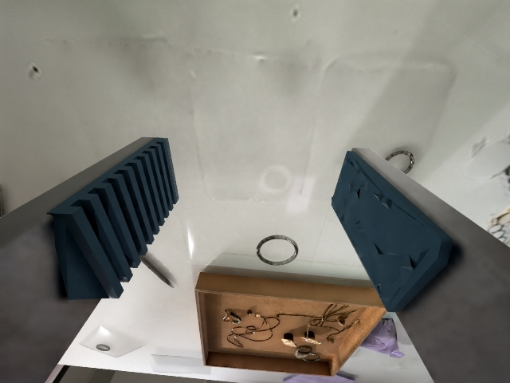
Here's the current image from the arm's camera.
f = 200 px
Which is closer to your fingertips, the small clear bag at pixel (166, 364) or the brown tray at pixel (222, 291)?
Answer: brown tray
